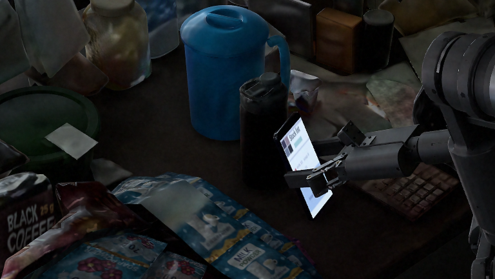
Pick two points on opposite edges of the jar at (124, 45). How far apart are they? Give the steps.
Physical size ≈ 10.7 cm
Endpoints: (85, 49), (149, 43)
Apparent size = sqrt((149 - 85)^2 + (49 - 43)^2) = 64 px
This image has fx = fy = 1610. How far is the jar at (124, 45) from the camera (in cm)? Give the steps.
Depth = focal length * physical size / apparent size = 1610 * 10.7 / 64 = 269.2 cm
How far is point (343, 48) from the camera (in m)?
2.731
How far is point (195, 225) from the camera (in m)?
2.334
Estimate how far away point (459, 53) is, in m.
1.764
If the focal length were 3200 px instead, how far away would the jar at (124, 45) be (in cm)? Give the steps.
Depth = focal length * physical size / apparent size = 3200 * 10.7 / 64 = 535.0 cm
